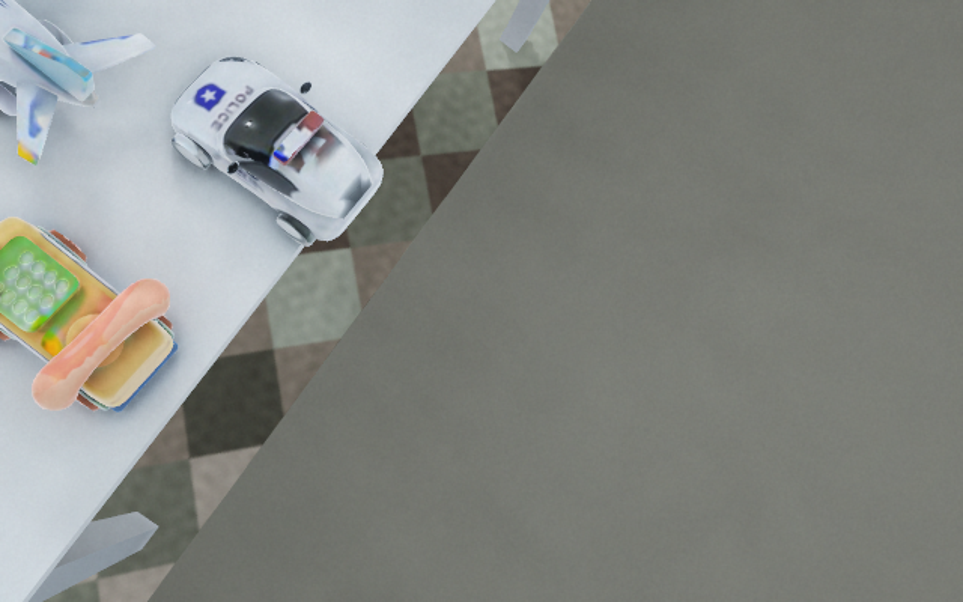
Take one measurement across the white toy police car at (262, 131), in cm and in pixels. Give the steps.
True span ~ 13.6 cm
Edges: (192, 80), (363, 206)
Apparent span = sqrt((363 - 192)**2 + (206 - 80)**2) = 212 px
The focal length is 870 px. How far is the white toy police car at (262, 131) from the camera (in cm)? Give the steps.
Distance from the camera = focal length * true span / apparent span = 870 * 13.6 / 212 = 55.8 cm
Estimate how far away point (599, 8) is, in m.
1.677
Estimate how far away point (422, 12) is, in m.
0.637
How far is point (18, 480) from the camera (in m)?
0.516
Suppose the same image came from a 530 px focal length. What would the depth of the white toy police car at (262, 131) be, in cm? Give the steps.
Distance from the camera = focal length * true span / apparent span = 530 * 13.6 / 212 = 34.0 cm
